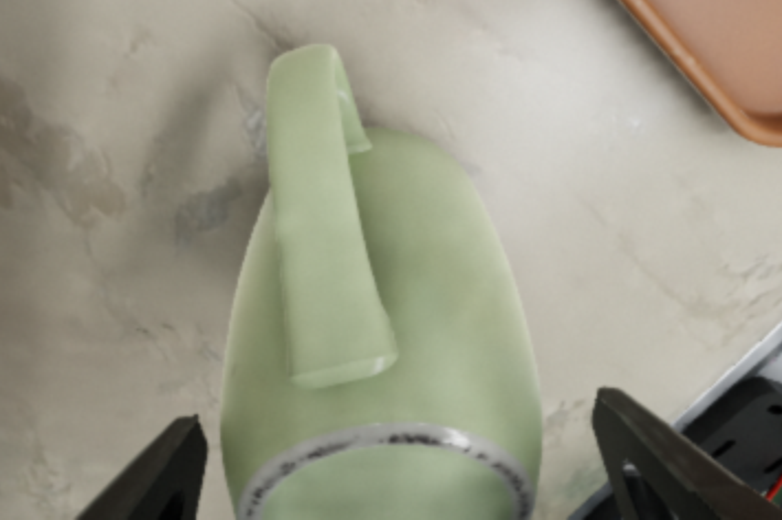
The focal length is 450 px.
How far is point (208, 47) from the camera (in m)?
0.143
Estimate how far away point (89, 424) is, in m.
0.220
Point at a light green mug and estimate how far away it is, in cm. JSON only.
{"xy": [373, 302], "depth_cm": 7.9}
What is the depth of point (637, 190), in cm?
17.5
